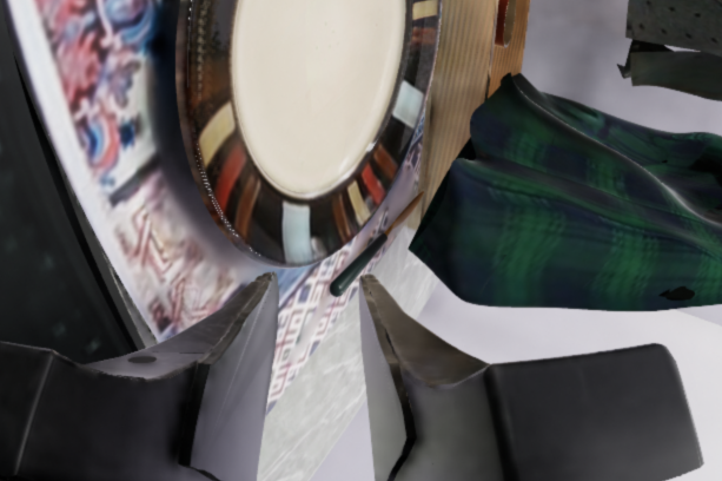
### how much further forward from the fingertips to the dark green plaid garment near <711, 229>
Report lengths in cm.
10.3 cm

### In the left-right direction, how far is the dark green plaid garment near <711, 229> from the fingers? Report lengths in cm.
right by 33.0 cm

### Is the plate near <275, 104> less than 4 cm from the gripper's fingertips? Write 1 for yes and 0 for no.
0

### gap between jaw tips and the surface at <227, 257>? Report lengths in cm.
8.4 cm

